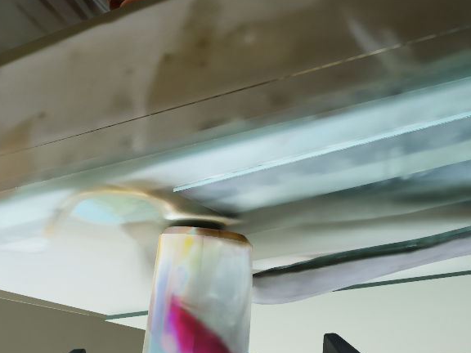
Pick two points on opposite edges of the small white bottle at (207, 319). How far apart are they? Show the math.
True size ≈ 2.5 cm
Edge pixels: (148, 315), (250, 322)
Apparent size = sqrt((250 - 148)^2 + (322 - 315)^2) = 102 px
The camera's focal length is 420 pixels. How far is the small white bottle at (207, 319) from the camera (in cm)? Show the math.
Depth = focal length * true size / apparent size = 420 * 2.5 / 102 = 10.3 cm
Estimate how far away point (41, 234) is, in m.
0.117
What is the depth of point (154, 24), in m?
0.105
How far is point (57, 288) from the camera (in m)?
0.172
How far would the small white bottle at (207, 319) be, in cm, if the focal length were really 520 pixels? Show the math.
Depth = focal length * true size / apparent size = 520 * 2.5 / 102 = 12.7 cm
